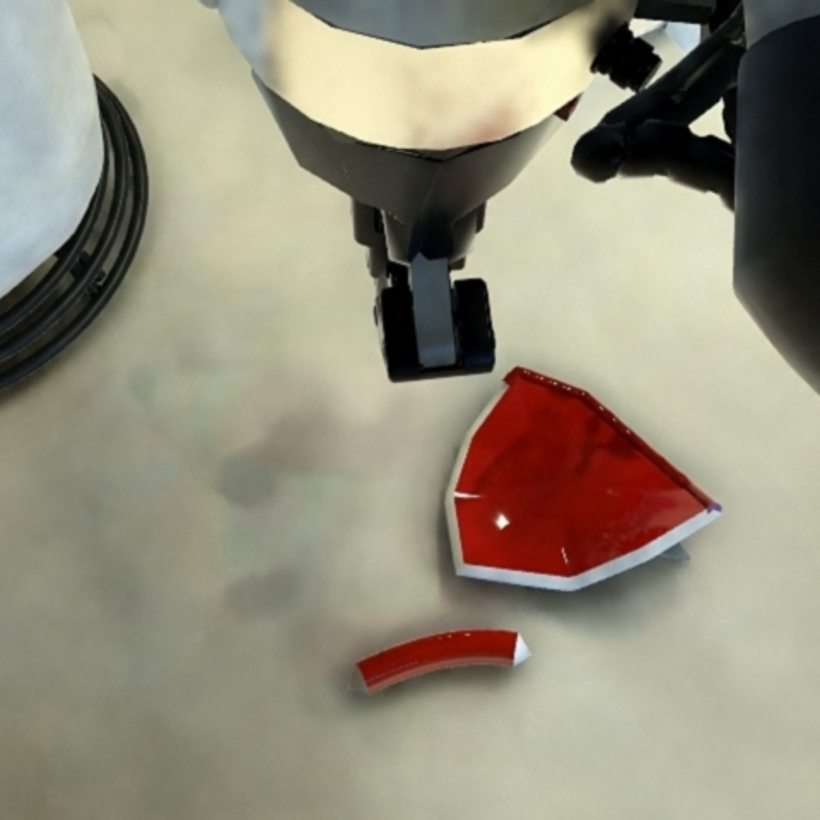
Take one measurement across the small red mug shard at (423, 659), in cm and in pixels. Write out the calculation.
True span: about 5.3 cm
Edges: (352, 674), (522, 640)
Span in the image = sqrt((522 - 352)^2 + (674 - 640)^2) = 173 px
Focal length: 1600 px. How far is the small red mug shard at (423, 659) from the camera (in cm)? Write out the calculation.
Depth = focal length * true span / span in the image = 1600 * 5.3 / 173 = 49.0 cm
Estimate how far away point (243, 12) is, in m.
0.292
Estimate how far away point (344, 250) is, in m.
0.579
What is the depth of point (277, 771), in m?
0.492
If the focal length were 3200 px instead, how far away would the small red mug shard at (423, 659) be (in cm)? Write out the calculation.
Depth = focal length * true span / span in the image = 3200 * 5.3 / 173 = 98.0 cm
